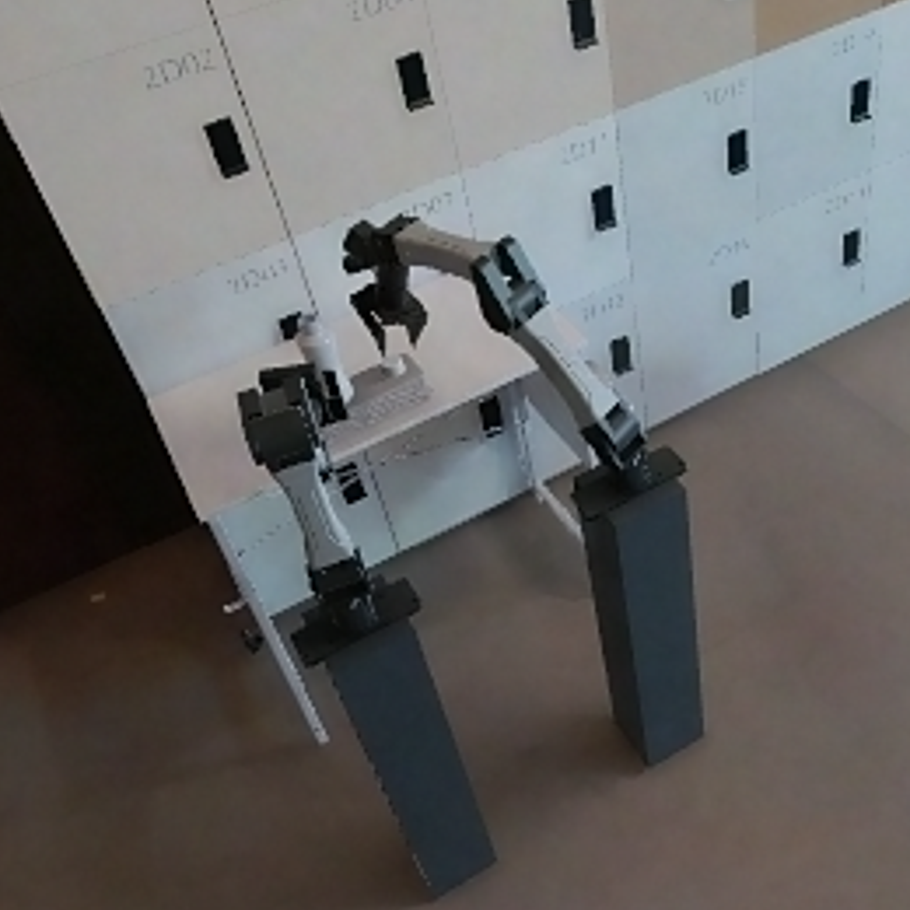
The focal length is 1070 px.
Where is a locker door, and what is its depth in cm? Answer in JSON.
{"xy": [180, 208], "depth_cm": 198.7}
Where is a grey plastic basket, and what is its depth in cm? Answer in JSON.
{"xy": [411, 393], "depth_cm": 200.4}
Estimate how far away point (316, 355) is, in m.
1.876
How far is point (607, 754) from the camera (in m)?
2.285
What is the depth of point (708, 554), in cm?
265.6
